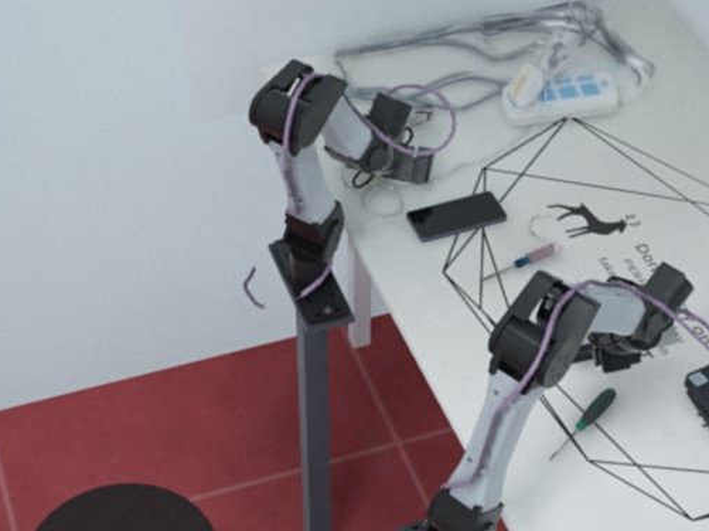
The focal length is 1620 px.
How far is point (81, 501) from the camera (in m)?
2.703
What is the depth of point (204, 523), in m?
2.669
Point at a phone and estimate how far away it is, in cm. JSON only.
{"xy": [453, 224], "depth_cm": 272.4}
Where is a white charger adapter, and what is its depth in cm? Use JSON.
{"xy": [520, 89], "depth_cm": 290.0}
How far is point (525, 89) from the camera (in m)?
2.900
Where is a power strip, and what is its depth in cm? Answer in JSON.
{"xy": [561, 98], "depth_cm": 293.1}
